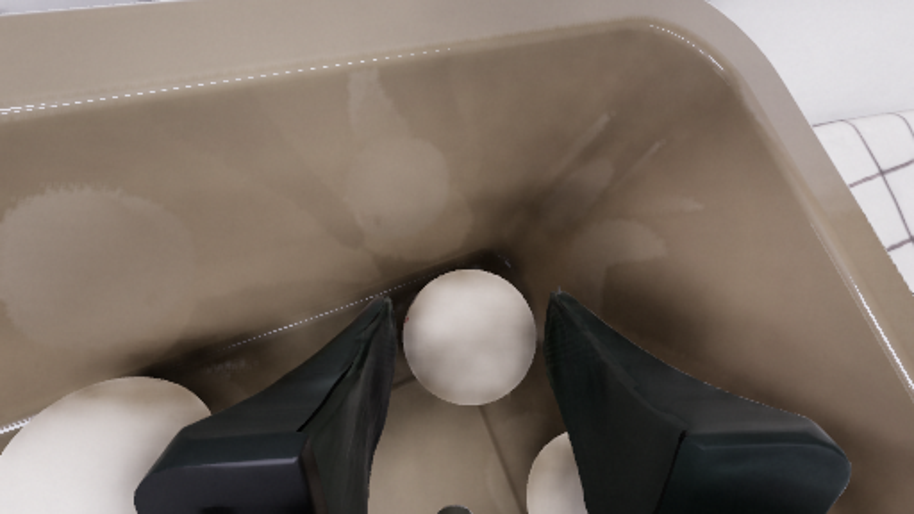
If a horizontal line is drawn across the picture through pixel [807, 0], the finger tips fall below it.
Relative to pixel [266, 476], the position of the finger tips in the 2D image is higher.
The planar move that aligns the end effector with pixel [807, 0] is 9 cm right and 9 cm up.
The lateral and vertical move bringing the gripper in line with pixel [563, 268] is 3 cm right and 1 cm up.
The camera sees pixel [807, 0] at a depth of 11 cm.
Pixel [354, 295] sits 4 cm from the gripper's fingertips.
